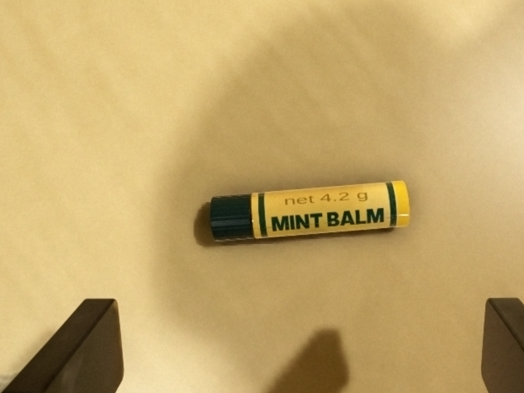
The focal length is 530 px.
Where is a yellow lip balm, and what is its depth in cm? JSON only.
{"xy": [278, 209], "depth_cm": 17.9}
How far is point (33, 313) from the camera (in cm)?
19.1
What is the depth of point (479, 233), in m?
0.20
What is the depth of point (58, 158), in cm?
19.8
